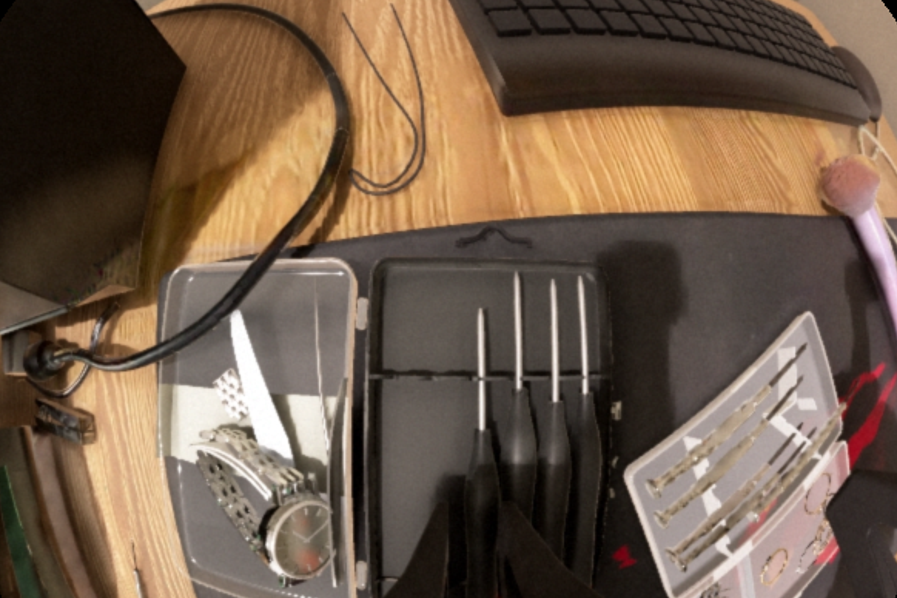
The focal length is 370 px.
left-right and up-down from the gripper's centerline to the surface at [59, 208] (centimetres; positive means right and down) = -15, -10
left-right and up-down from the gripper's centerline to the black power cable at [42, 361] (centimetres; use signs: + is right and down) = -21, -3
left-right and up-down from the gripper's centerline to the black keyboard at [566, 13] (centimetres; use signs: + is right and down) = +5, -17
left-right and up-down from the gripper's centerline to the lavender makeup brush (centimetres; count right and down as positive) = +20, -11
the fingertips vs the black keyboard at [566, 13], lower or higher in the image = lower
